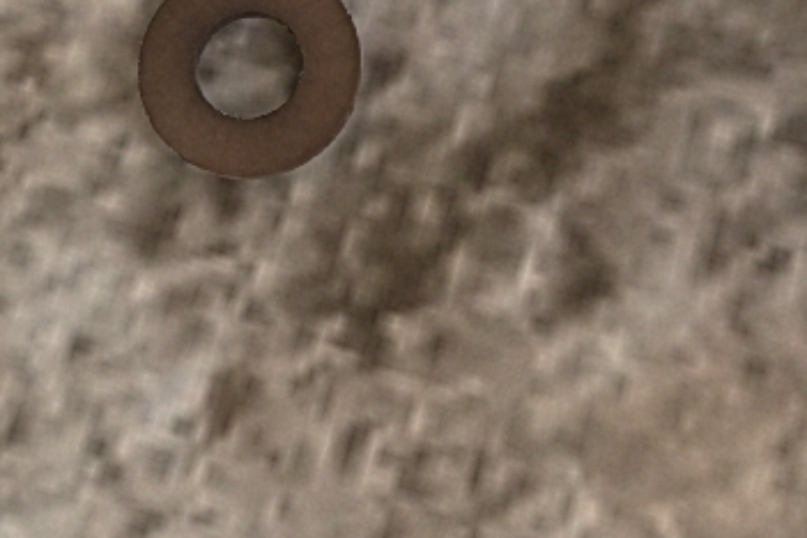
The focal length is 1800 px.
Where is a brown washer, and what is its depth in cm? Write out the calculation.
Position in the image: (270, 150)
Edge pixels: (138, 68), (363, 68)
Apparent size = 363 - 138 = 225 px
Real size ≈ 2.3 cm
Depth = focal length * real size / apparent size = 1800 * 2.3 / 225 = 18.4 cm
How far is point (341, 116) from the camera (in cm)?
18.0
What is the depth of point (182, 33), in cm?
18.5
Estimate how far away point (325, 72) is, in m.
0.181
